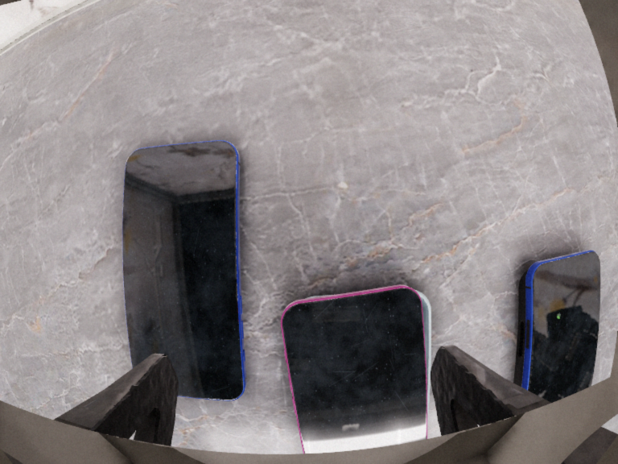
camera range to the black phone case at pixel 521,310 = 0.16 metres.
measured depth of the surface at 337,206 = 0.17 metres.
farther one between the surface at 319,312 and the surface at 162,122 = The surface at 162,122.
the surface at 249,215 distance from lens = 0.17 metres.
